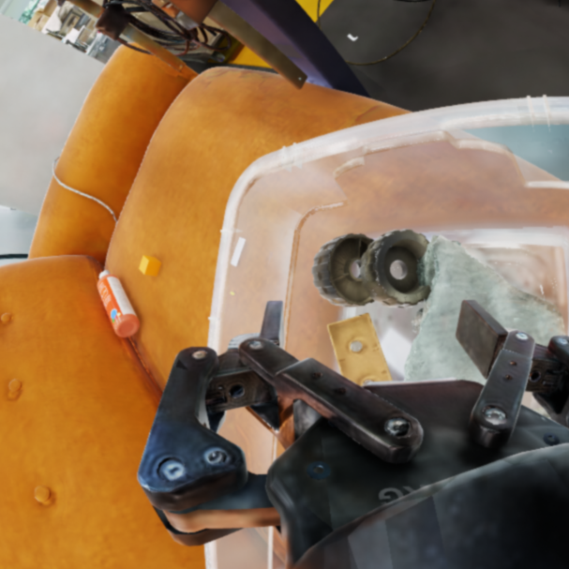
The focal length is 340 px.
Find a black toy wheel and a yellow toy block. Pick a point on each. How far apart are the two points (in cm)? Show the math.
Black toy wheel: pixel (409, 288), depth ≈ 26.3 cm
Yellow toy block: pixel (367, 361), depth ≈ 28.3 cm
Difference in the image plane ≈ 6.9 cm
Depth difference = 28.3 − 26.3 = 2.0 cm
Distance = √(difference in the image plane² + depth difference²) = √(6.9² + 2.0²) = 7.2 cm
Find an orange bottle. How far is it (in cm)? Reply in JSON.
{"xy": [118, 319], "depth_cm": 54.2}
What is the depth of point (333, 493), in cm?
6.0
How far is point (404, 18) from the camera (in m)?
0.837
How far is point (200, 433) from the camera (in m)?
0.072
